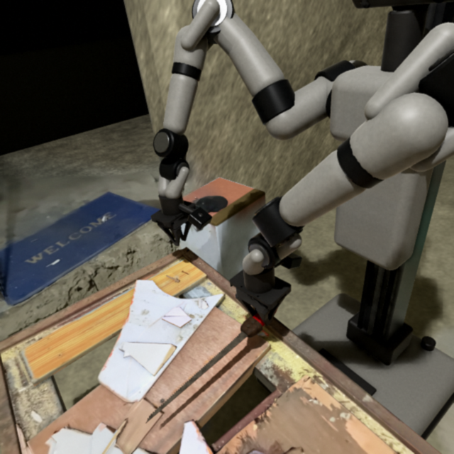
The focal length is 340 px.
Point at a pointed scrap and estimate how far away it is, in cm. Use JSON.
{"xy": [177, 318], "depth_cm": 79.6}
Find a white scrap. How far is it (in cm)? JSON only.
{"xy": [151, 360], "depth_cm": 70.7}
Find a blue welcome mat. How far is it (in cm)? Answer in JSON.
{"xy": [46, 261], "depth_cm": 162.1}
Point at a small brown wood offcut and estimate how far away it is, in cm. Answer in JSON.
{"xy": [134, 438], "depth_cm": 58.2}
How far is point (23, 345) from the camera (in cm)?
80.5
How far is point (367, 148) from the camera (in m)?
0.360
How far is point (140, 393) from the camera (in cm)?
65.2
